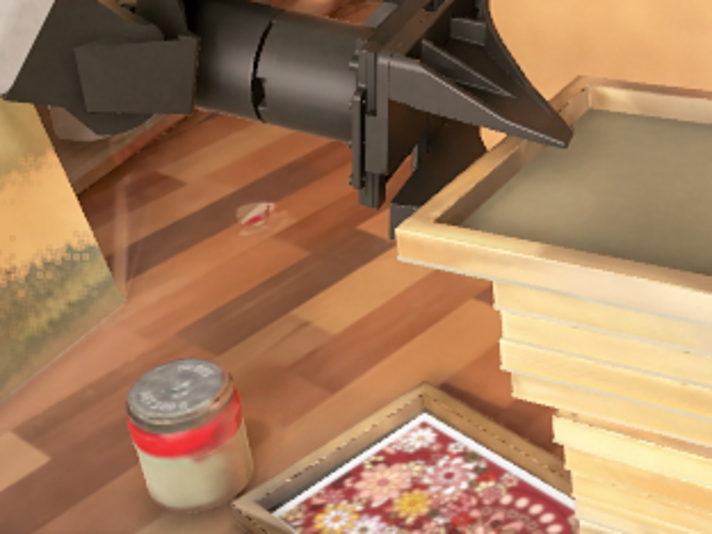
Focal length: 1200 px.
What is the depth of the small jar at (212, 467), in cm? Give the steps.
True size: about 6.6 cm
Edges: (148, 487), (250, 456)
Size in the image = sqrt((250 - 148)^2 + (487 - 456)^2) = 107 px
Depth = focal length * true size / size in the image = 1200 * 6.6 / 107 = 74.0 cm
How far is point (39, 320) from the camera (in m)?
0.926
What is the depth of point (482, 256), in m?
0.432
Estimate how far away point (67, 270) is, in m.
0.953
